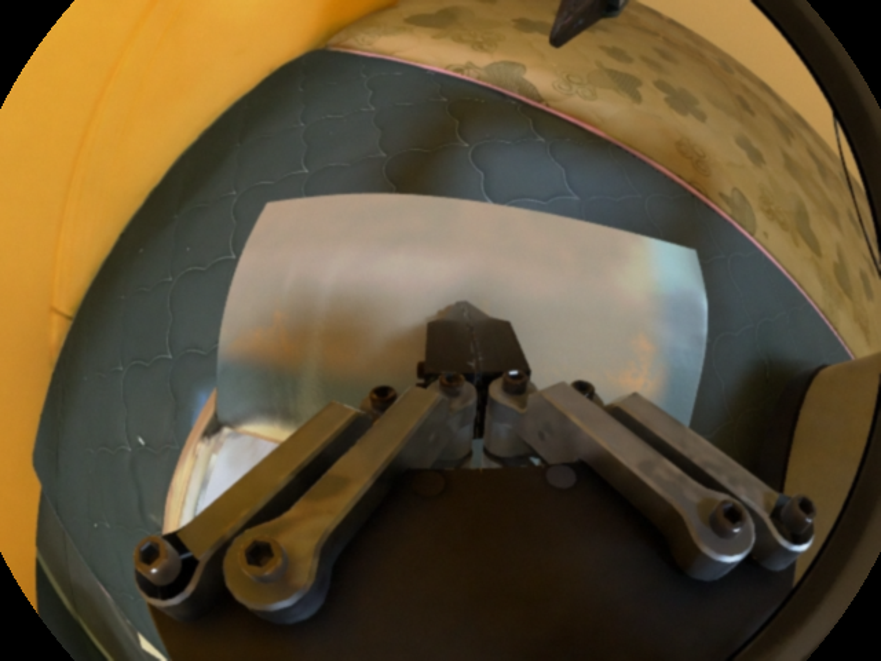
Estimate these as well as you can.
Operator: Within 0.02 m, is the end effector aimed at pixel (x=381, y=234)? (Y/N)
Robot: N
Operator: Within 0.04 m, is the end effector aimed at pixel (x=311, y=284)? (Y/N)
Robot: N
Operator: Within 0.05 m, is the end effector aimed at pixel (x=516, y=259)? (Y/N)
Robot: Y
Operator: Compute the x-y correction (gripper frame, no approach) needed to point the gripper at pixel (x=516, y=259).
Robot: The alignment correction needed for pixel (x=516, y=259) in the tool frame is 0.024 m to the right and 0.016 m up.
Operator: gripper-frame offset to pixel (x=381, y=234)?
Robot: Using the gripper's own axes, the move from the fingertips to pixel (x=381, y=234) is 0.034 m to the left, 0.024 m up and 0.025 m forward.
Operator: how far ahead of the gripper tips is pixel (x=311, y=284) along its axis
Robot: Moving straight along its axis, the tool tip reaches the level of pixel (x=311, y=284) after 0.012 m.
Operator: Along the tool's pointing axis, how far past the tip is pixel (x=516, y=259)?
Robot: The along-axis distance from the fingertips to pixel (x=516, y=259) works out to 0.011 m.
